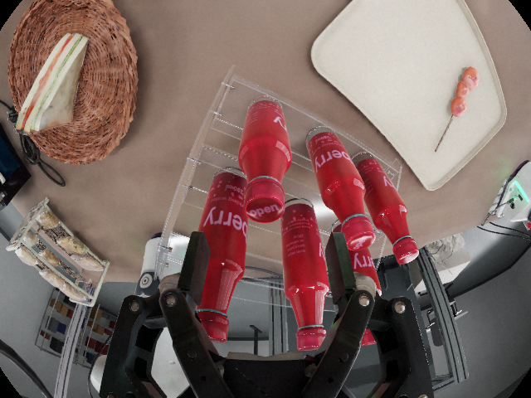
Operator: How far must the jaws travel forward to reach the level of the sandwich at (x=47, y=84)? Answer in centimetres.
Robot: 12.4 centimetres
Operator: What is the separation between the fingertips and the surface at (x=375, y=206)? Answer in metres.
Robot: 0.179 metres
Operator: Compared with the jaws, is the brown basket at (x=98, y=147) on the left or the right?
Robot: Left
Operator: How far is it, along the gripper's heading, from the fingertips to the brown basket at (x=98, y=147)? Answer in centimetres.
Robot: 16.5 centimetres
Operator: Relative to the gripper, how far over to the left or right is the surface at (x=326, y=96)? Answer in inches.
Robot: Right by 3.2 inches
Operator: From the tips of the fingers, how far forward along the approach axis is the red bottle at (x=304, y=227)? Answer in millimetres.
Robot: 78 millimetres
